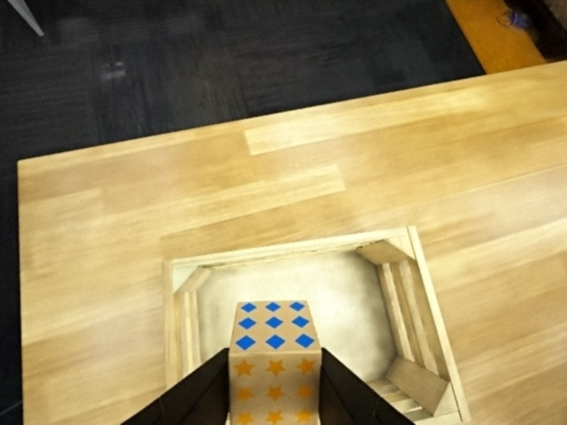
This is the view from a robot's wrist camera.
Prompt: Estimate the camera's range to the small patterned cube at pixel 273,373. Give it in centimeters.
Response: Roughly 7.9 centimeters

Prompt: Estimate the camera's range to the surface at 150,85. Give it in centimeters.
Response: Roughly 107.0 centimeters

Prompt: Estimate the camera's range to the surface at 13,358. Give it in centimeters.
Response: Roughly 77.2 centimeters

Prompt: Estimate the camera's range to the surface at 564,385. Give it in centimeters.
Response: Roughly 20.4 centimeters

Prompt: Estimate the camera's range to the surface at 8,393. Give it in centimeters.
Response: Roughly 74.7 centimeters

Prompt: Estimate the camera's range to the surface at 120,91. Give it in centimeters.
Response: Roughly 104.9 centimeters

